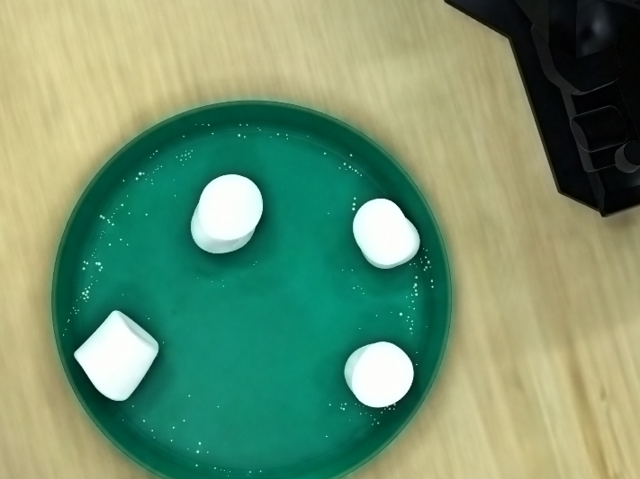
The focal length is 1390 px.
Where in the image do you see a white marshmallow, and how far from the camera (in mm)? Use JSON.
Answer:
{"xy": [128, 360], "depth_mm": 623}

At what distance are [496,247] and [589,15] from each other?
120mm

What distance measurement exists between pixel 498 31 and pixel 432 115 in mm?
52

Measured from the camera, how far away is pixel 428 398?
664mm

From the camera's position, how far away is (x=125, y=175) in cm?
65.8

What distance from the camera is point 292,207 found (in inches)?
26.12

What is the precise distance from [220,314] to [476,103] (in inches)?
6.33

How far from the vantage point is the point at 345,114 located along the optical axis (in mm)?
674

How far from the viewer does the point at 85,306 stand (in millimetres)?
653

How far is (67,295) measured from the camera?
0.647 meters

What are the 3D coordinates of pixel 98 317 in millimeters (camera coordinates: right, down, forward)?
(-104, 37, 653)

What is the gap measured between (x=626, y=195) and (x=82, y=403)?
27.2cm

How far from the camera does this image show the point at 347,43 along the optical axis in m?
0.677

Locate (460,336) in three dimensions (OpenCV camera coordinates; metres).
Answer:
(0.067, 0.047, 0.667)

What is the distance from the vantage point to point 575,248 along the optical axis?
674 mm
